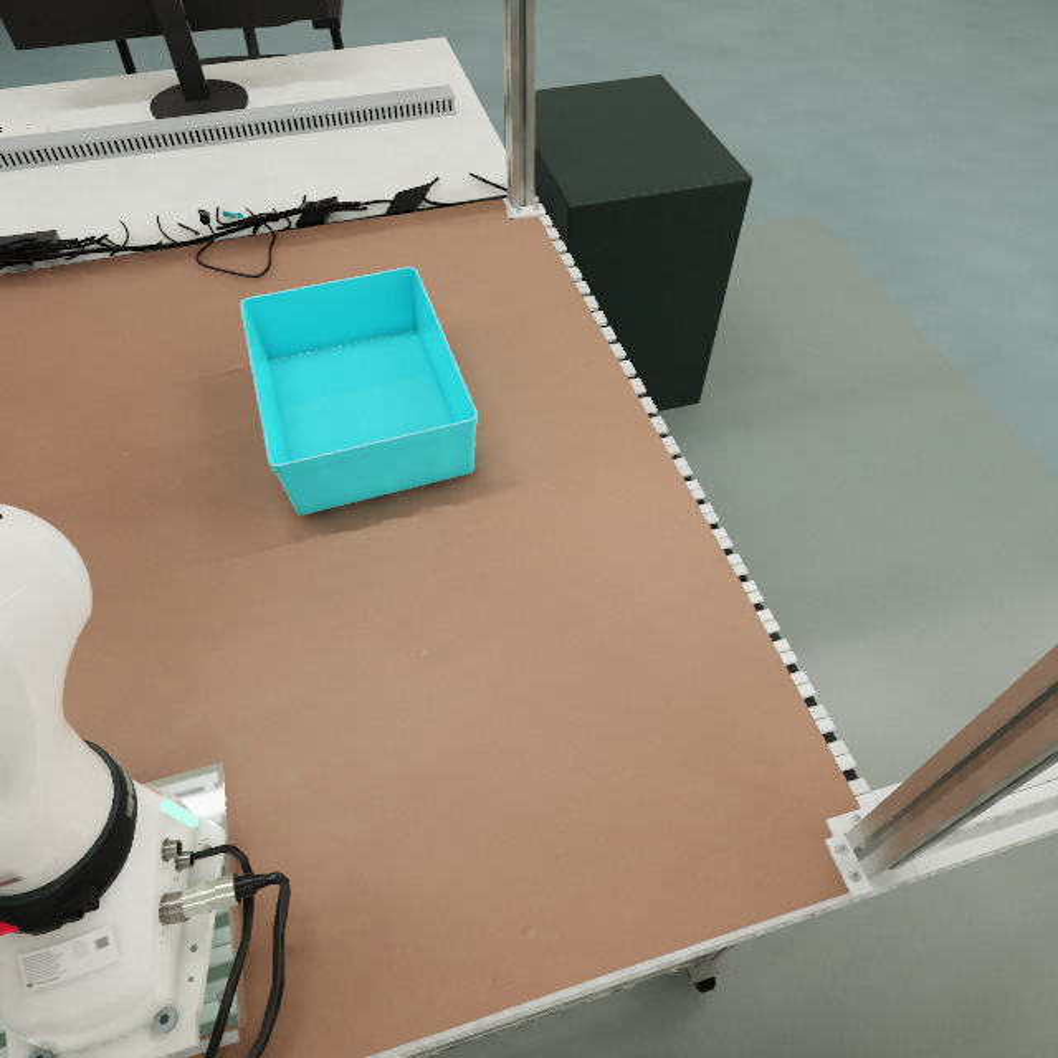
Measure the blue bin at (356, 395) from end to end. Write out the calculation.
Actual span ≈ 24.9 cm
Opposite edges: (259, 409), (459, 369)
Apparent span = √((459 − 259)² + (409 − 369)²) = 204 px
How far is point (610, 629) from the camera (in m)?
0.851
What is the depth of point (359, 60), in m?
1.769
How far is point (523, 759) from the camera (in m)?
0.762
